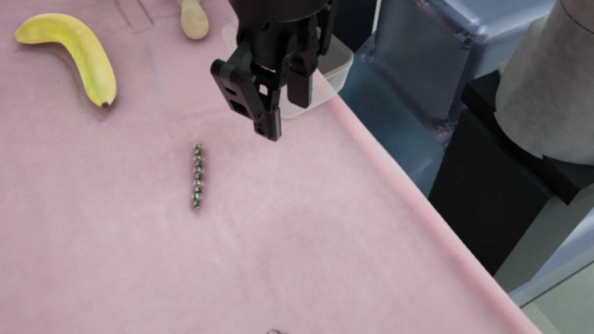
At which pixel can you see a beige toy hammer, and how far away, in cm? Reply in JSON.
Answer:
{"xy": [198, 21], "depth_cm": 65.0}

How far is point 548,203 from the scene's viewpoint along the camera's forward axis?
538 millimetres

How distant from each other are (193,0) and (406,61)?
1.073 feet

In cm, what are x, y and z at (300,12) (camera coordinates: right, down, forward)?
(0.2, -10.0, 33.2)

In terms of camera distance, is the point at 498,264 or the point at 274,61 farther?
the point at 498,264

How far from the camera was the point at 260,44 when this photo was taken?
13.68 inches

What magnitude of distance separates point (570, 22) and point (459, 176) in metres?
0.249

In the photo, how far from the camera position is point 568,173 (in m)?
0.511

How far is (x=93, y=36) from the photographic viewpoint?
61.8 cm

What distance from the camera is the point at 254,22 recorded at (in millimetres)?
337

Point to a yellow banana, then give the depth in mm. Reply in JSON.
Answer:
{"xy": [80, 38], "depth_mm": 609}

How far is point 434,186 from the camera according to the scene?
717mm

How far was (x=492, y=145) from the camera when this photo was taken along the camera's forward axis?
57.5 centimetres

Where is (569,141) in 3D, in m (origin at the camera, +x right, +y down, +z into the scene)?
(0.269, -0.026, 0.506)

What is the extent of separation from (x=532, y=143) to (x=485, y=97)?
0.079 metres

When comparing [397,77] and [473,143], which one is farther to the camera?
[397,77]

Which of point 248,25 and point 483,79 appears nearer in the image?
point 248,25

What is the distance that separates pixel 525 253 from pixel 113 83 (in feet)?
1.799

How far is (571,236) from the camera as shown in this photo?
89.8 cm
